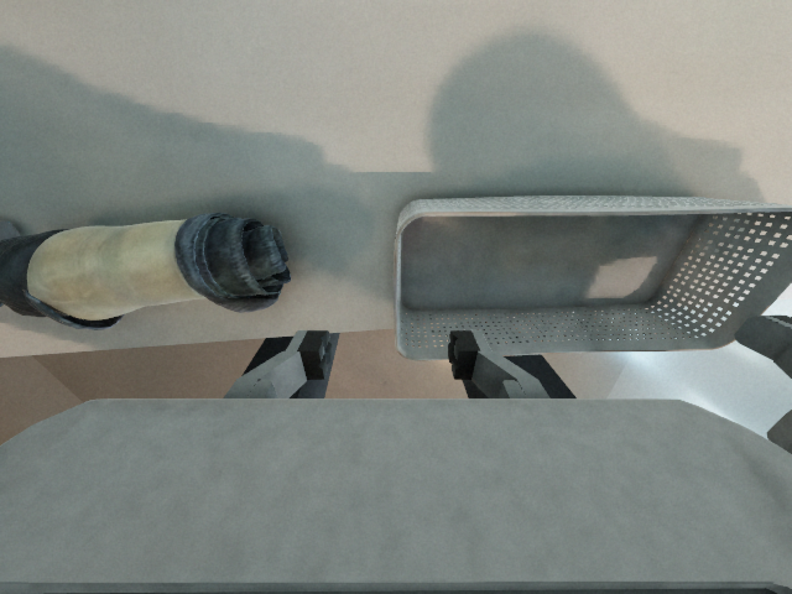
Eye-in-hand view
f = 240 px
Tell me how to nudge the arm so it's aiming right at the shovel at pixel <66, 267>. I need it in millimeters. -> Approximately 172 millimetres left and 31 millimetres up.
Tell me how to nudge the arm so it's aiming right at the container at pixel <515, 266>. I need it in millimeters. -> Approximately 100 millimetres right and 5 millimetres up.
Tell me how to nudge the arm so it's aiming right at pixel <24, 140>. I need it in millimeters. -> Approximately 216 millimetres left and 91 millimetres up.
Tell me how to nudge the arm so it's aiming right at pixel <753, 73>. I need it in millimeters. -> Approximately 216 millimetres right and 125 millimetres up.
